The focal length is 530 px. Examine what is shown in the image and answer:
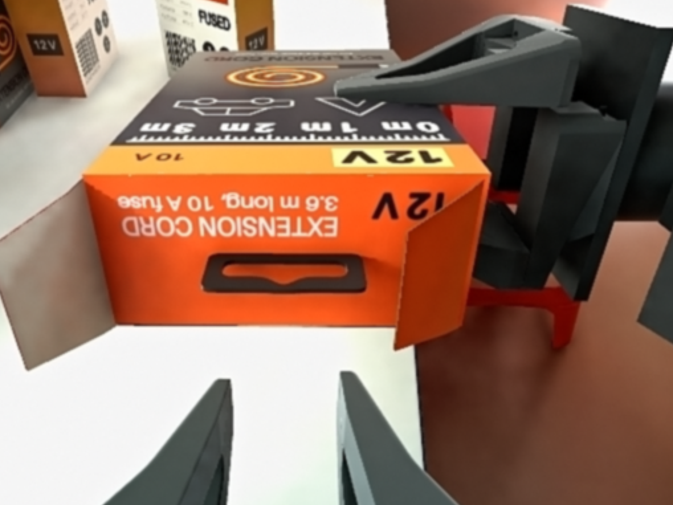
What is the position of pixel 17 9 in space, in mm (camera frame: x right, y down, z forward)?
(-281, -214, 441)

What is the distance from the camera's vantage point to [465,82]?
0.599ft

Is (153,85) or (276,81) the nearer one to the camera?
(276,81)

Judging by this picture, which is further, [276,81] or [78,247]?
[276,81]

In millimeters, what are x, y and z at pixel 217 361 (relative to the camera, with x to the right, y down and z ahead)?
(-65, 60, 287)

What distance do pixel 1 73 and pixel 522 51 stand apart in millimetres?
464

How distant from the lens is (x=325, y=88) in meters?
0.21

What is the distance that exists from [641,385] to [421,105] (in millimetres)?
1225

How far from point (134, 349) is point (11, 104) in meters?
0.32

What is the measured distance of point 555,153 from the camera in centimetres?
19.0

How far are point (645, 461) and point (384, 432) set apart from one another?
3.933 feet

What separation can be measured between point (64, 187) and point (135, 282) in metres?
0.29

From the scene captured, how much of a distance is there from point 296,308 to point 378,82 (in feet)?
0.30

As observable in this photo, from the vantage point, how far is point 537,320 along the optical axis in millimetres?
1316

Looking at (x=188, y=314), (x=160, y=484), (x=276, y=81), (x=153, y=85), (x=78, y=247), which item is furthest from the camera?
(x=153, y=85)

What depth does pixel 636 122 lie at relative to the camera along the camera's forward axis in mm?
186

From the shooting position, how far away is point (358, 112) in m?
0.18

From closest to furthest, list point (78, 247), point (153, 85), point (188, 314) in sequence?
point (78, 247)
point (188, 314)
point (153, 85)

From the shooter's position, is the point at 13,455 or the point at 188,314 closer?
the point at 188,314

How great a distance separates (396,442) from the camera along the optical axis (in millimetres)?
82

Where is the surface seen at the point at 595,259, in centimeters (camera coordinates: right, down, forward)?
(9.8, 0.2, 21.3)

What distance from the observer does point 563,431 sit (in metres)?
1.11

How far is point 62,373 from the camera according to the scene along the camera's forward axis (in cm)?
27.5
